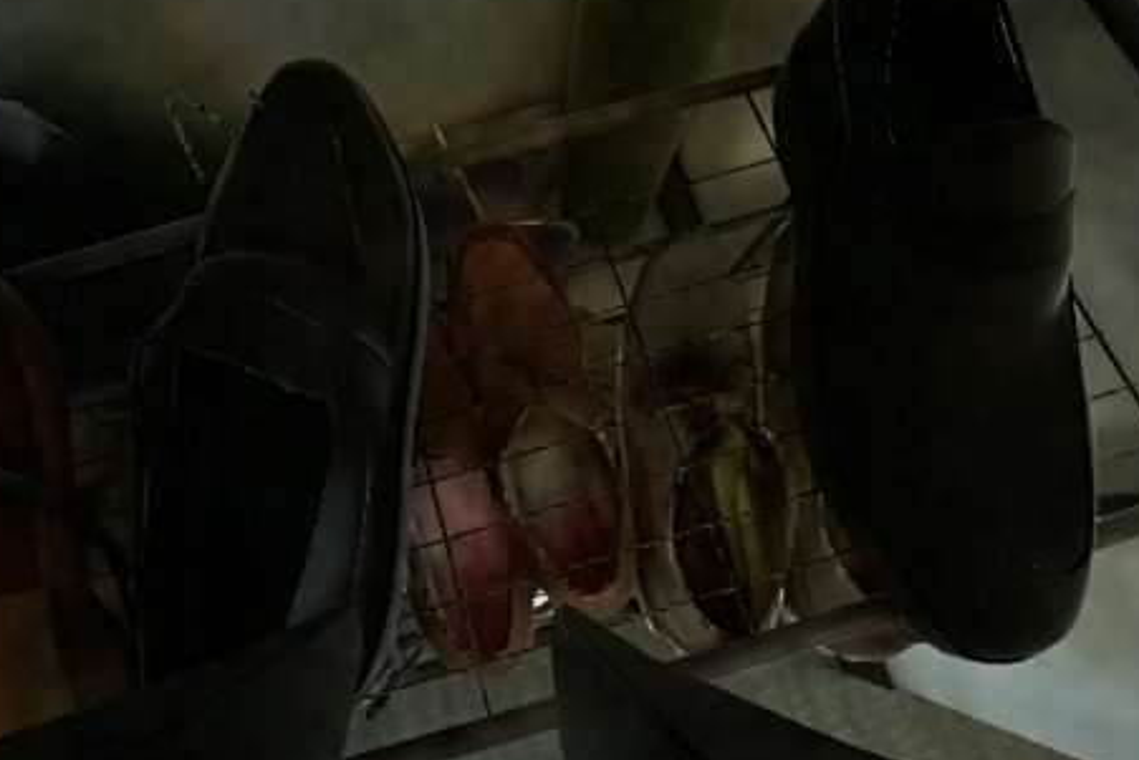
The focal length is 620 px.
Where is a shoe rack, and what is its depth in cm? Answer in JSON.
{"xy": [852, 622], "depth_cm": 26.8}
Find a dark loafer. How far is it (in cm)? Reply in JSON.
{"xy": [220, 546], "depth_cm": 26.1}
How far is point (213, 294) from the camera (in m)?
0.227
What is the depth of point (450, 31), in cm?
58.8
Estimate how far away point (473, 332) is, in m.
0.473
